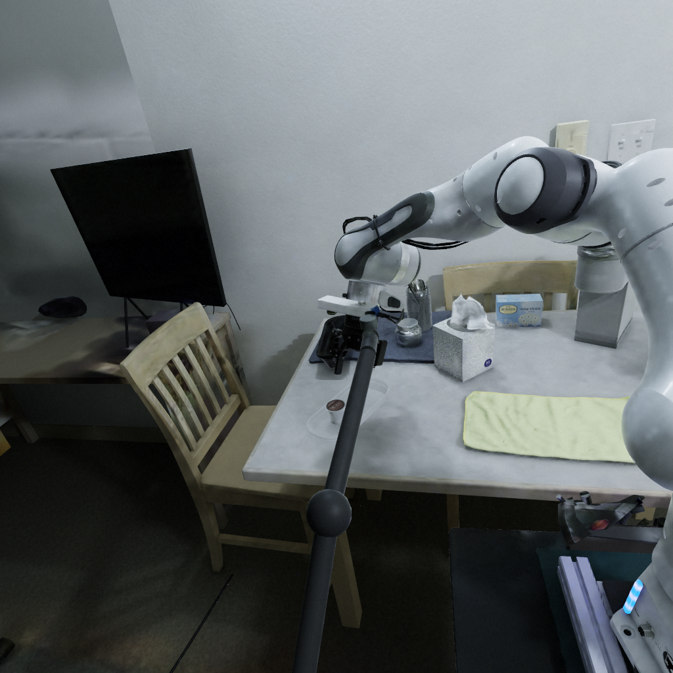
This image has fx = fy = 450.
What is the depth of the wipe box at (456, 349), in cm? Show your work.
Actual size ≈ 15.5 cm
Edges: (433, 349), (494, 351)
Size in pixels = √((494 − 433)² + (351 − 349)²) = 61 px
Depth = focal length × actual size ÷ size in pixels = 450 × 15.5 ÷ 61 = 114.3 cm
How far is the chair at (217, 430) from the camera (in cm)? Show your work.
Actual size ≈ 82.8 cm
Edges: (167, 320), (272, 549)
Size in pixels = √((272 − 167)² + (549 − 320)²) = 252 px
Depth = focal length × actual size ÷ size in pixels = 450 × 82.8 ÷ 252 = 147.9 cm
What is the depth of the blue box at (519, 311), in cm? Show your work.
Actual size ≈ 10.1 cm
Edges: (519, 294), (519, 327)
Size in pixels = 327 − 294 = 33 px
Depth = focal length × actual size ÷ size in pixels = 450 × 10.1 ÷ 33 = 137.7 cm
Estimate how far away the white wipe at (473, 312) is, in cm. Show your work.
Actual size ≈ 7.2 cm
Edges: (468, 329), (477, 301)
Size in pixels = √((477 − 468)² + (329 − 301)²) = 29 px
Depth = focal length × actual size ÷ size in pixels = 450 × 7.2 ÷ 29 = 111.7 cm
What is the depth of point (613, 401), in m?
0.993
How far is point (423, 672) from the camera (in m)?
1.256
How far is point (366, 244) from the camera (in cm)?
82.0
